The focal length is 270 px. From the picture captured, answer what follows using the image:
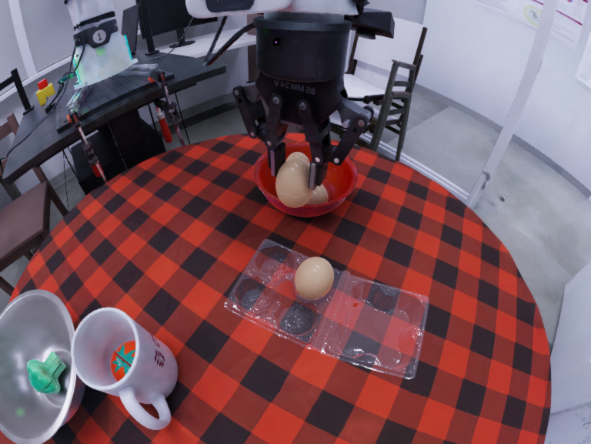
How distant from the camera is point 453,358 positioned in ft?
0.873

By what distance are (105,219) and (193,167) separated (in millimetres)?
202

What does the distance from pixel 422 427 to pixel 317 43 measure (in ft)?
1.238

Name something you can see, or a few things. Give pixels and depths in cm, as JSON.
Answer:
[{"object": "green broccoli toy", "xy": [56, 388], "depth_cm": 19.0}, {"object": "white mug", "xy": [105, 326], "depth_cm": 21.7}, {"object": "emergency stop switch box", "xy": [48, 88], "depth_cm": 57.9}, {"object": "clear plastic egg carton", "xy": [365, 344], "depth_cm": 28.4}]

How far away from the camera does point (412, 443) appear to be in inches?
7.95

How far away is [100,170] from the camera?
46.9cm

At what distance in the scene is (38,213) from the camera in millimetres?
795

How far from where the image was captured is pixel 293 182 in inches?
11.02

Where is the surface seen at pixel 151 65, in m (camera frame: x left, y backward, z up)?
(0.364, -0.533, 0.397)

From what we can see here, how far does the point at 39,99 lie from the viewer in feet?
1.871

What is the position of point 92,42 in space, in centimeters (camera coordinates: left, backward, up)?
(46.6, -39.3, 41.3)

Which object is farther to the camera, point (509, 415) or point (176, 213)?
point (176, 213)

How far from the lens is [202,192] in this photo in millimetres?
455

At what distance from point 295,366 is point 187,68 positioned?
2.325 feet

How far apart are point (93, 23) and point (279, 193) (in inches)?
24.08

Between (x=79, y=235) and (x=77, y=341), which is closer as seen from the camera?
(x=77, y=341)

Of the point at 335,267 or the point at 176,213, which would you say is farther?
the point at 176,213

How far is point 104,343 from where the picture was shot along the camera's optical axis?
22.1 centimetres
